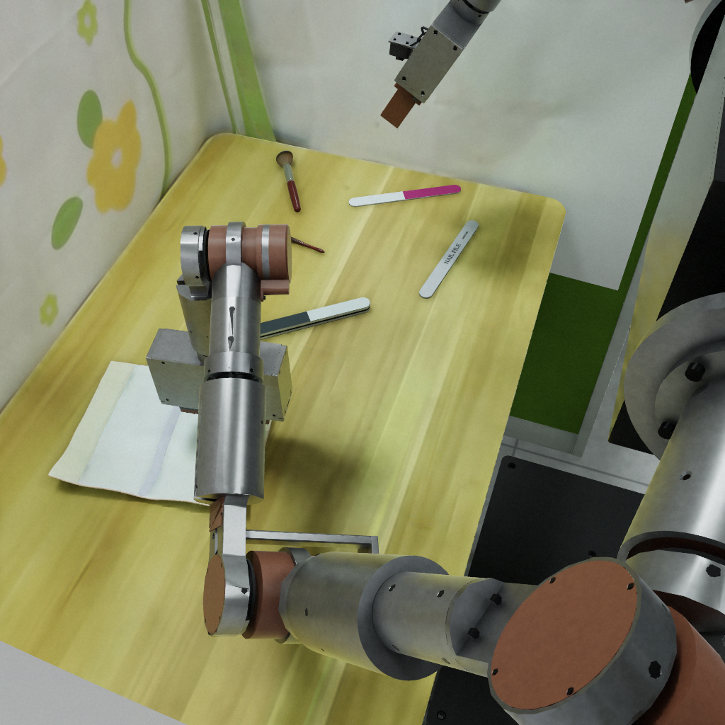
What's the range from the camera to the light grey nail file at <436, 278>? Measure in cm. 117.4 cm
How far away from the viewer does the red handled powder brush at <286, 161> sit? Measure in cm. 132.3 cm
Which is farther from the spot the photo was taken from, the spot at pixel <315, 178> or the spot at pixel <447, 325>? the spot at pixel <315, 178>
